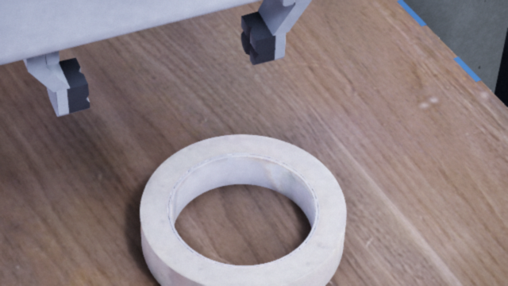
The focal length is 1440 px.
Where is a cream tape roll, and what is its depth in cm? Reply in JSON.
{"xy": [199, 168], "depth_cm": 81.3}
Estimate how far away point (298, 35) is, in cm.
92.6
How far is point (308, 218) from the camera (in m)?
0.818
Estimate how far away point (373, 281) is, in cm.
78.9
